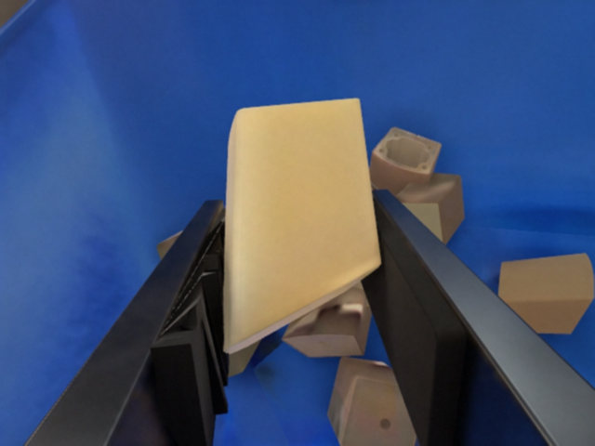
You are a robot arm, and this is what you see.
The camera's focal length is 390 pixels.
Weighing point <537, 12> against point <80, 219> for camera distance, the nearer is point <80, 219>.
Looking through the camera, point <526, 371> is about 3.4 cm away.
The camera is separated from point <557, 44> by 22.8 cm.
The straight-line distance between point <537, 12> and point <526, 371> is 26.0 cm.
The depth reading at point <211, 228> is 7.1 cm.
